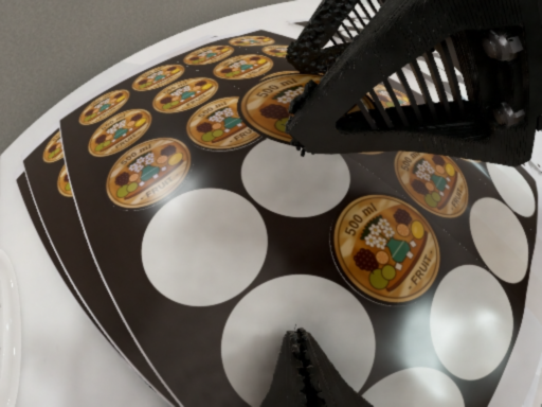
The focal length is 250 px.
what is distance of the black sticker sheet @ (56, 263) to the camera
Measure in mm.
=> Approximately 106 mm.
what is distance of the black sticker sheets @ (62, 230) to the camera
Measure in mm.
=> Approximately 116 mm.
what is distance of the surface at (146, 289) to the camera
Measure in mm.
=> Approximately 98 mm.
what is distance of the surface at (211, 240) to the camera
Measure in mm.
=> Approximately 114 mm.
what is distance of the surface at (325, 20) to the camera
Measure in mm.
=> Approximately 93 mm.
